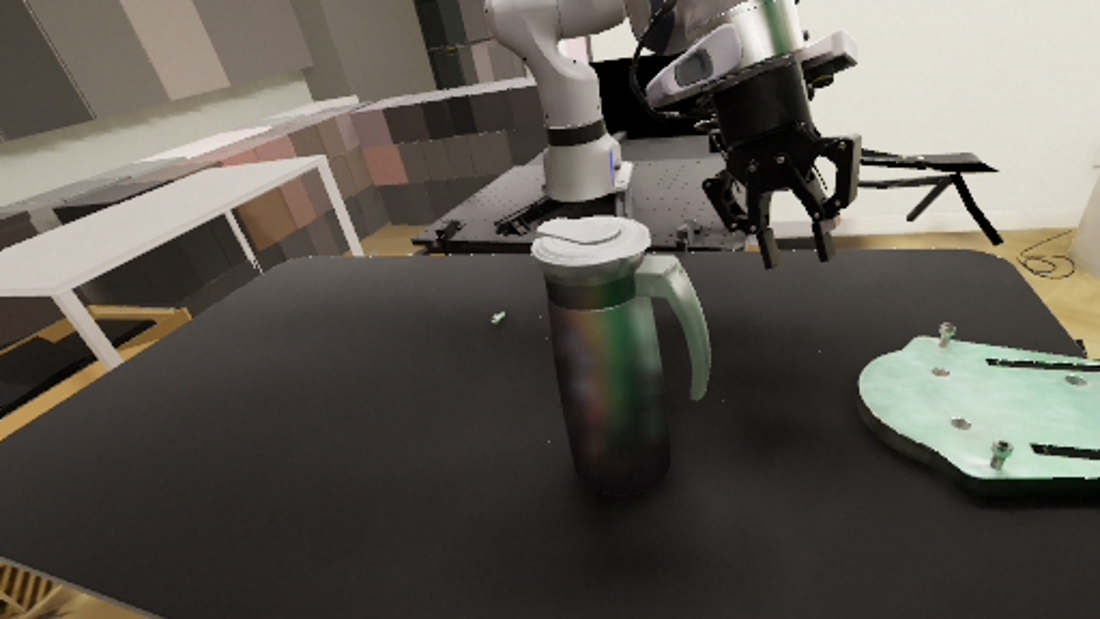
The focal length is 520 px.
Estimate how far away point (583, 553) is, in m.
0.43
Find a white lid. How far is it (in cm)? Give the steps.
Location: (630, 237)
Edges: (532, 247), (650, 247)
Apparent size = 650 - 532 = 118 px
Real size ≈ 8.7 cm
Depth = focal length × real size / apparent size = 520 × 8.7 / 118 = 38.3 cm
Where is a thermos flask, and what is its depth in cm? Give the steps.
Location: (624, 435)
Edges: (558, 387), (710, 362)
Apparent size = √((710 - 558)² + (387 - 362)²) = 154 px
Real size ≈ 12.2 cm
Depth = focal length × real size / apparent size = 520 × 12.2 / 154 = 41.2 cm
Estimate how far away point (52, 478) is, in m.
0.64
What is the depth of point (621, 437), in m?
0.42
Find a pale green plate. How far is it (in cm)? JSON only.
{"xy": [982, 394], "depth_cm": 46.7}
